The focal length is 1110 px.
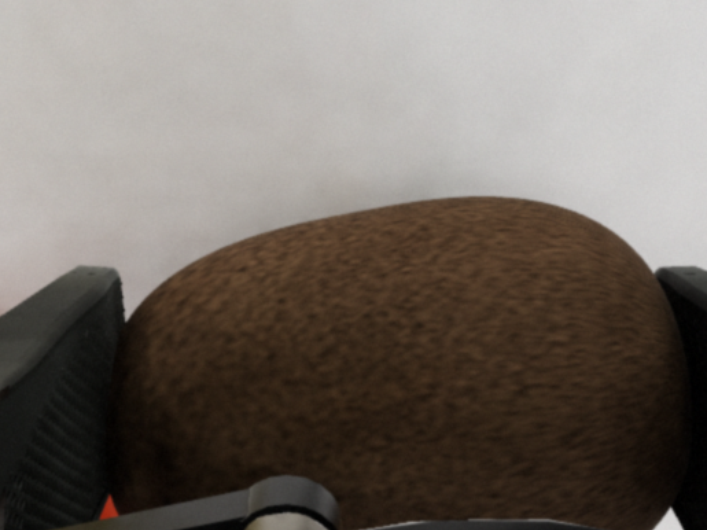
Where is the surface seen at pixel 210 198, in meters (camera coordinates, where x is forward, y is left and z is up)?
(0.186, 0.024, 0.011)

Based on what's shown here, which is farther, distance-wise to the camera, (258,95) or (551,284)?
(258,95)

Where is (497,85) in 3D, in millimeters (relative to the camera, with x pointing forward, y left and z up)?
(178, -23, 29)

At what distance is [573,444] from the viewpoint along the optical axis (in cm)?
12.4

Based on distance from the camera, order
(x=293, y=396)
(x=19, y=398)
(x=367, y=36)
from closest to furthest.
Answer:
(x=19, y=398) → (x=293, y=396) → (x=367, y=36)

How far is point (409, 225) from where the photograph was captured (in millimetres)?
138

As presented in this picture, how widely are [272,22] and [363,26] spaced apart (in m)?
0.014

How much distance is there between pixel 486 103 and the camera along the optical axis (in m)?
0.180

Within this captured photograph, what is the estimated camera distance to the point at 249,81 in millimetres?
175

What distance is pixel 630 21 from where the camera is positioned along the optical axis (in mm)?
174

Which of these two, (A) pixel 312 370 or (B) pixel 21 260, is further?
(B) pixel 21 260

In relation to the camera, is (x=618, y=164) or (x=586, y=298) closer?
(x=586, y=298)

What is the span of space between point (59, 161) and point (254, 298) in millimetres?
63

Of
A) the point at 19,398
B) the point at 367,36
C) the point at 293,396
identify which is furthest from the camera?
the point at 367,36

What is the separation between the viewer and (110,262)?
7.54 inches

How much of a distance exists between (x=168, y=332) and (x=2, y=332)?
2.3 centimetres

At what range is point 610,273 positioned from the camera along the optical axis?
132 mm

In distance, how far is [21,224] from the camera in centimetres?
18.7

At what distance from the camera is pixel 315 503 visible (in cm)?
7.4

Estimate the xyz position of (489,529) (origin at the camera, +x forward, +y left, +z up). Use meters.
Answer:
(0.063, -0.008, -0.015)

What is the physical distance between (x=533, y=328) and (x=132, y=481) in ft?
0.169

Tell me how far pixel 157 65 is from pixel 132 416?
0.063m

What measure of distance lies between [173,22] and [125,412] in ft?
0.214
